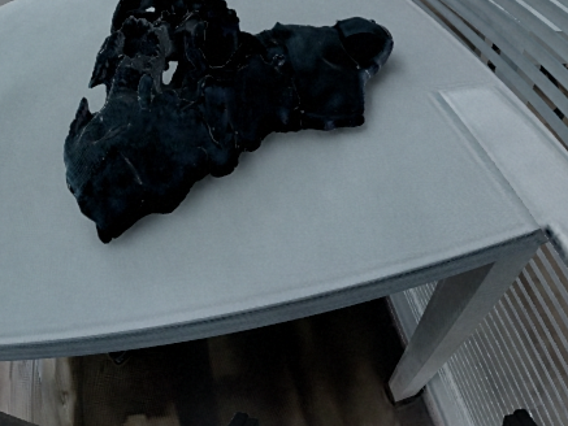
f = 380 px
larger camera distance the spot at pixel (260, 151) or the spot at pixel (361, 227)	The spot at pixel (260, 151)
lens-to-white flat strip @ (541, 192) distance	21.7cm
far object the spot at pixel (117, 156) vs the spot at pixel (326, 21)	The spot at pixel (326, 21)
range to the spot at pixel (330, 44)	28.7cm
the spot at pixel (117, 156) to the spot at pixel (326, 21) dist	31.3cm
